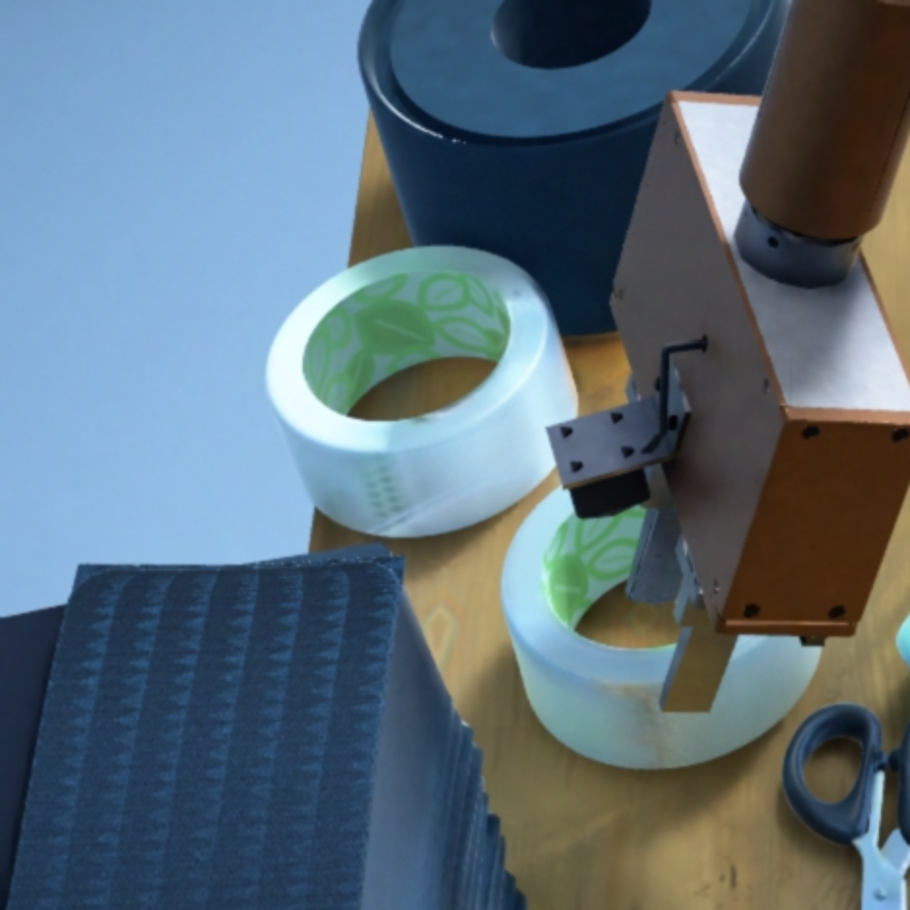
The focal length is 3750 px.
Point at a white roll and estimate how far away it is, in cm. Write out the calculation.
Position in the image: (468, 299)
Endpoints: (281, 438), (562, 344)
Size in pixels = sqrt((562 - 281)**2 + (438 - 344)**2) = 296 px
Actual size ~ 10.5 cm
Depth = focal length * actual size / size in pixels = 3750 * 10.5 / 296 = 133.0 cm
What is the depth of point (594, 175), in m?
1.331
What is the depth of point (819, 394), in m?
1.051
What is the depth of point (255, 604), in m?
1.055
